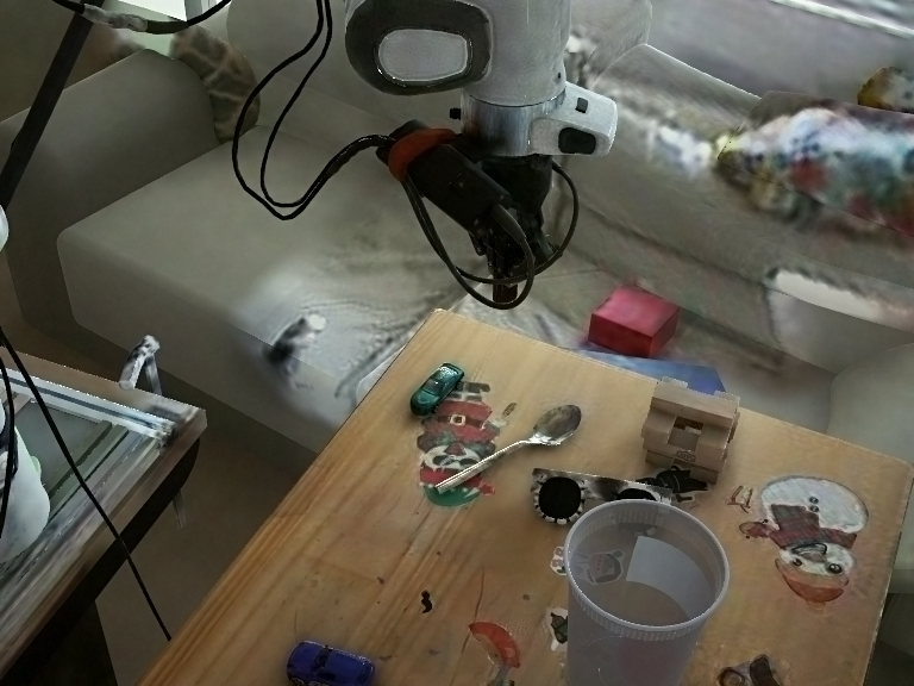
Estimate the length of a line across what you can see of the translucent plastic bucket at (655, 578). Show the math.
Physical span ≈ 10.8 cm
Edge pixels: (568, 592), (725, 592)
Apparent span = 725 - 568 = 157 px
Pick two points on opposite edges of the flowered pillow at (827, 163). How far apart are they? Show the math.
Physical span ≈ 18.6 cm
Edge pixels: (814, 200), (849, 103)
Apparent span = sqrt((849 - 814)^2 + (200 - 103)^2) = 103 px
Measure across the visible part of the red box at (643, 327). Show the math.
Physical span ≈ 15.1 cm
Edge pixels: (596, 309), (670, 338)
Apparent span = sqrt((670 - 596)^2 + (338 - 309)^2) = 79 px
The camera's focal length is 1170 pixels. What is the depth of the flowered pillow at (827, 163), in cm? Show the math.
Distance from the camera = focal length * physical span / apparent span = 1170 * 18.6 / 103 = 211.3 cm
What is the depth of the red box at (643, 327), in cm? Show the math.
Distance from the camera = focal length * physical span / apparent span = 1170 * 15.1 / 79 = 223.6 cm
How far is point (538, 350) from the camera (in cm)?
120.8
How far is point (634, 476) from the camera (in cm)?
107.7
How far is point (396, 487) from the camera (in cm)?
105.7
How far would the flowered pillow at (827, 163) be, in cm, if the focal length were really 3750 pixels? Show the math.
Distance from the camera = focal length * physical span / apparent span = 3750 * 18.6 / 103 = 677.2 cm
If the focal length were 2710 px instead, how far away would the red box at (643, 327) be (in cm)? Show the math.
Distance from the camera = focal length * physical span / apparent span = 2710 * 15.1 / 79 = 518.0 cm
